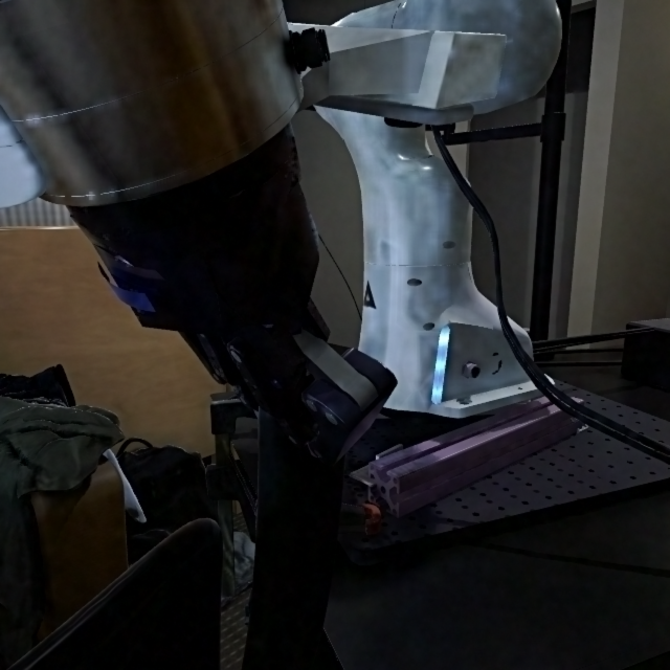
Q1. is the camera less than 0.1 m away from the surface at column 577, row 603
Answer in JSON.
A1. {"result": false}

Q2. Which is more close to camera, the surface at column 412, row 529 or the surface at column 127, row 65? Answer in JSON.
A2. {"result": "surface at column 127, row 65"}

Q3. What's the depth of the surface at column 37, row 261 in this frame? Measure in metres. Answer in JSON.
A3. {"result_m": 1.31}

